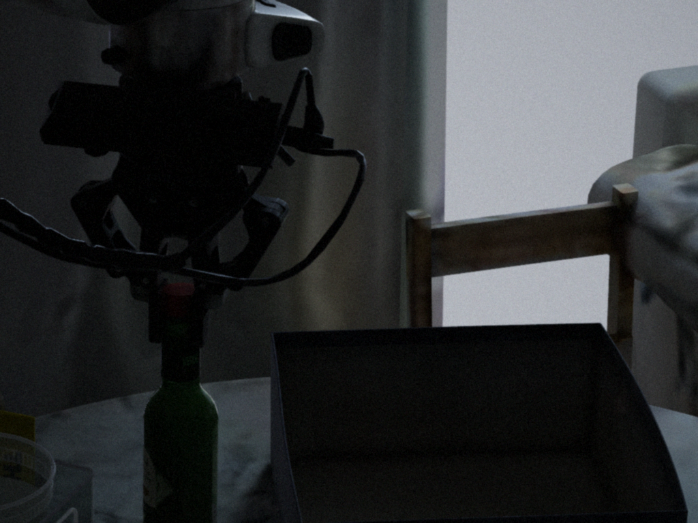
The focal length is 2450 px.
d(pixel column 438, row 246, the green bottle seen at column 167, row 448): 1.31 metres
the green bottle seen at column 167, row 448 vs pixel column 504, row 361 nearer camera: the green bottle seen at column 167, row 448
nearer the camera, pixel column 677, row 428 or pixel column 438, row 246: pixel column 677, row 428
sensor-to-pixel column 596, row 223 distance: 2.89 metres
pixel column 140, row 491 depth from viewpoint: 1.95 metres
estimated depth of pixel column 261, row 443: 2.02 metres
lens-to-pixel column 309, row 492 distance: 1.95 metres
